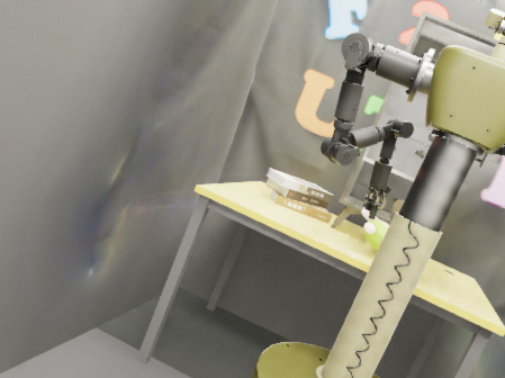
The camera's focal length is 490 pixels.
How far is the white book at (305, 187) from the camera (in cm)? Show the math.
Actual span ~ 30.9 cm
Edge pixels: (267, 174), (332, 197)
Span in pixels = sqrt((332 - 267)**2 + (197 - 174)**2) = 69 px
Depth = focal length * actual span / span in pixels = 490 * 30.9 / 69 = 219.4 cm
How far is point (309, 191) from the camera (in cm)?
213.0
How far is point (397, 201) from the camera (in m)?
2.068
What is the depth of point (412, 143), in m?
2.252
